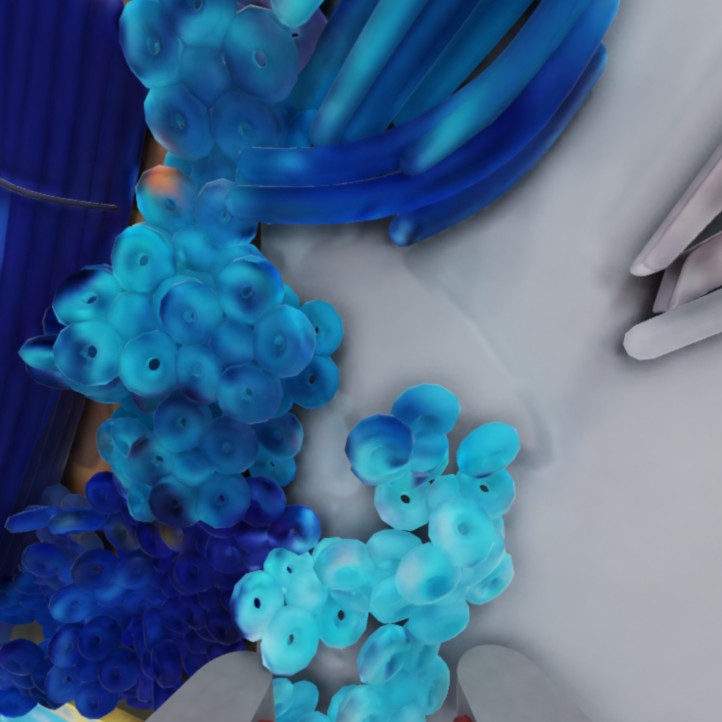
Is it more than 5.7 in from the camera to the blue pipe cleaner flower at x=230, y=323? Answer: No.
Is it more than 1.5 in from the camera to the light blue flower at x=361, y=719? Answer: Yes.
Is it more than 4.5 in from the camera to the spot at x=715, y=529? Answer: No.
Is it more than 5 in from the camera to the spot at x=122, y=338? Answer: No.
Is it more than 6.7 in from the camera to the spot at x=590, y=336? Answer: No.
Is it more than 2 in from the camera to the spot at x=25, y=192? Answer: Yes.
